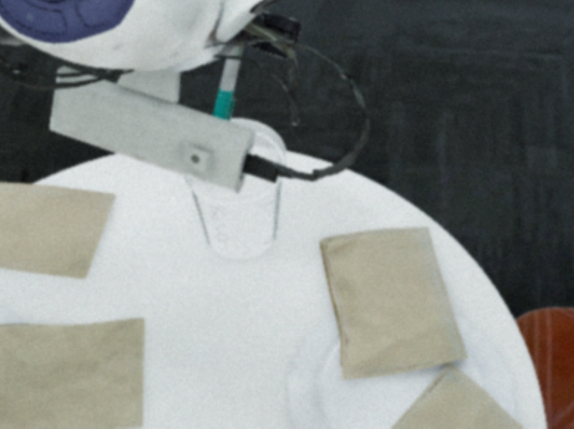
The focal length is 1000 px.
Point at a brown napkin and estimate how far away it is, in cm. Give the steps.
Position in the image: (381, 311)
Opposite edges: (333, 310), (446, 291)
Apparent size = √((446 - 333)² + (310 - 291)²) = 115 px
Physical size ≈ 10.3 cm
Distance from the camera = focal length · physical size / apparent size = 1000 · 10.3 / 115 = 89.6 cm
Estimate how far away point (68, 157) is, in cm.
202.5
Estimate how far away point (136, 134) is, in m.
0.623
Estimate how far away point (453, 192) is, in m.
1.910
